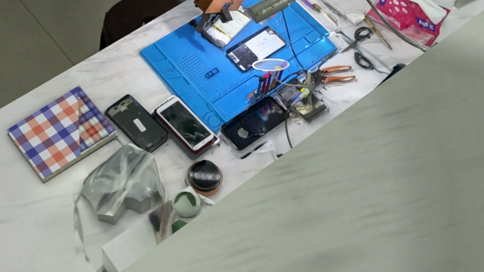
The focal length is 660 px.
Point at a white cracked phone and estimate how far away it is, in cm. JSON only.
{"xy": [195, 127], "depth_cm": 158.7}
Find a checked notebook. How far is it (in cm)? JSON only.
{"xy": [42, 131], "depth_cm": 156.9}
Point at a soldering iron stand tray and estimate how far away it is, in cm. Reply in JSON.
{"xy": [310, 108], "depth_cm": 164.3}
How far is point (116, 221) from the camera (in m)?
1.486
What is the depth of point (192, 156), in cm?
157.1
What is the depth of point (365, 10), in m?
1.802
